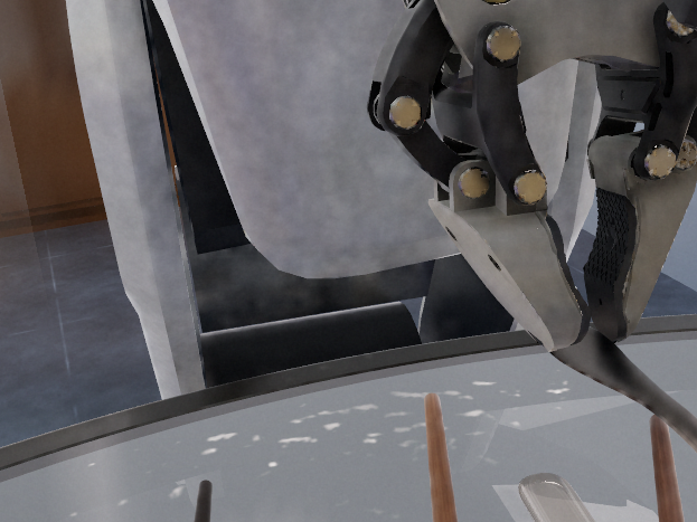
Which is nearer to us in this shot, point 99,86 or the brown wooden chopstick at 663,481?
brown wooden chopstick at 663,481
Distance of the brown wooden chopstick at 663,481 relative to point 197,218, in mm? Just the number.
252
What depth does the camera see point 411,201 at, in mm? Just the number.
402
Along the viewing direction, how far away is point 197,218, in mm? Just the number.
439
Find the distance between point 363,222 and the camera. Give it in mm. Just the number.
402
